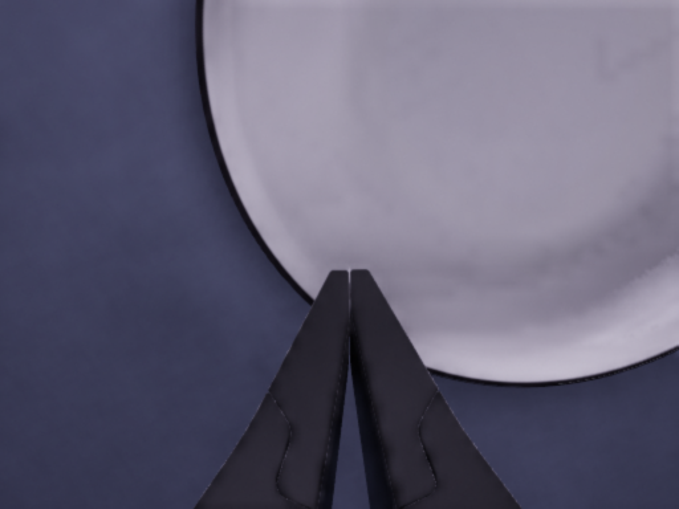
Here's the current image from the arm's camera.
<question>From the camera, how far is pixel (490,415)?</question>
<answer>167 mm</answer>
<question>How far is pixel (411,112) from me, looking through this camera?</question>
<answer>134 mm</answer>
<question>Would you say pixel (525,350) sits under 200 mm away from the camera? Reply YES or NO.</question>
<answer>YES</answer>
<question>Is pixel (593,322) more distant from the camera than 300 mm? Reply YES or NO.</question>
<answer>NO</answer>
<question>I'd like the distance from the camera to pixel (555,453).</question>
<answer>172 mm</answer>
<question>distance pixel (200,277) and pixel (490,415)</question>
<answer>117 mm</answer>
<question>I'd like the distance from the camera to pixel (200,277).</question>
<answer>151 mm</answer>
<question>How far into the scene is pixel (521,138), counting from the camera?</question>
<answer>137 mm</answer>
